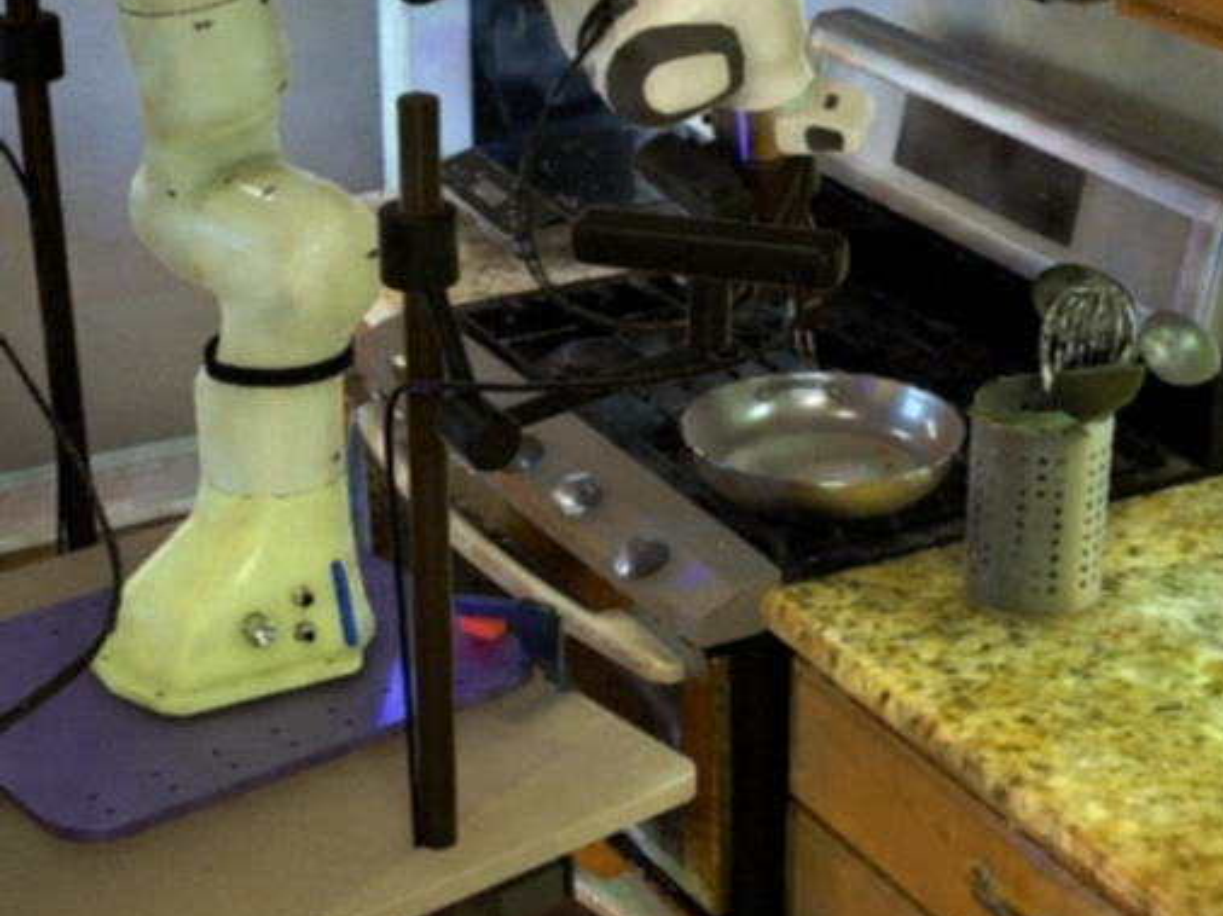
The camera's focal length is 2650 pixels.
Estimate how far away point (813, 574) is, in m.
2.36
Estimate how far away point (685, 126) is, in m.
3.38
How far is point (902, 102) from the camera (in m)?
2.89
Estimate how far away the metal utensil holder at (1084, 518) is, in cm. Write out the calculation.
Real size: about 12.0 cm
Opposite edges: (967, 510), (1106, 518)
Size in the image = sqrt((1106 - 967)^2 + (518 - 510)^2) = 139 px
Distance = focal length * real size / size in the image = 2650 * 12.0 / 139 = 228.8 cm
